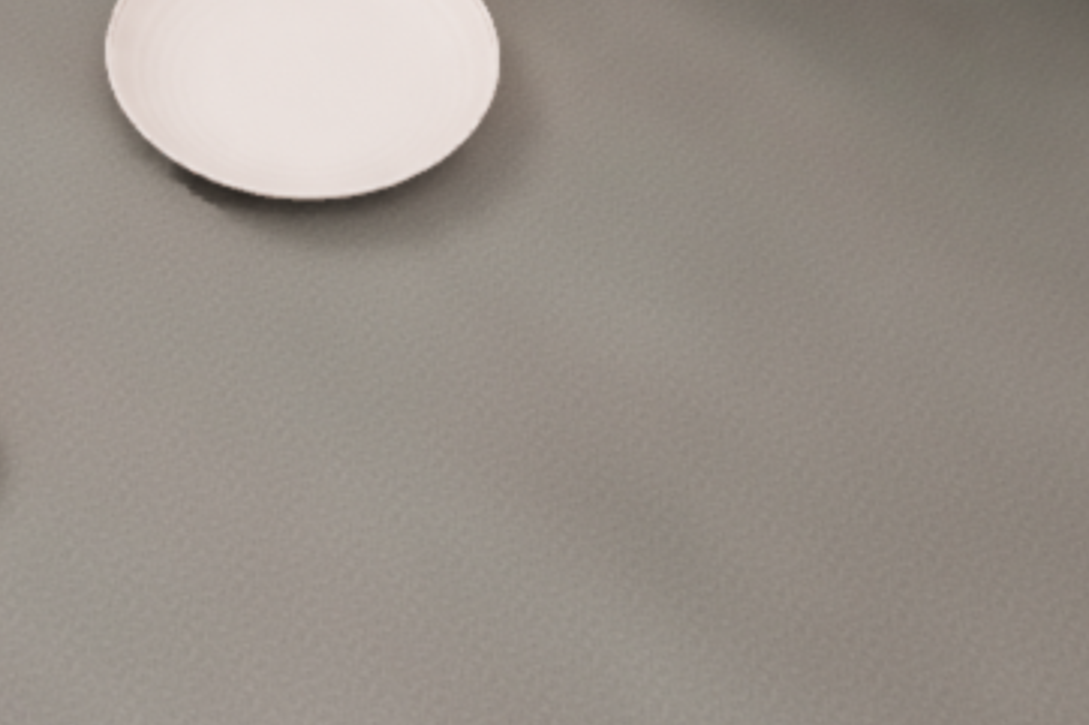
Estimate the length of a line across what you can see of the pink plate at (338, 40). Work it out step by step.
True span ≈ 20.2 cm
Opposite edges: (105, 55), (499, 55)
Span in the image = 499 − 105 = 394 px
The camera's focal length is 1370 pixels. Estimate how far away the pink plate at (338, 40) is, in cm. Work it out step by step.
Distance = focal length × true span ÷ span in the image = 1370 × 20.2 ÷ 394 = 70.2 cm
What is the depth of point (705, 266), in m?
0.673
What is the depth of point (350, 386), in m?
0.615
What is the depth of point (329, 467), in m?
0.590
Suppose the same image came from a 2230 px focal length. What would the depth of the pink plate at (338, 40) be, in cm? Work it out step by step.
Distance = focal length × true span ÷ span in the image = 2230 × 20.2 ÷ 394 = 114.3 cm
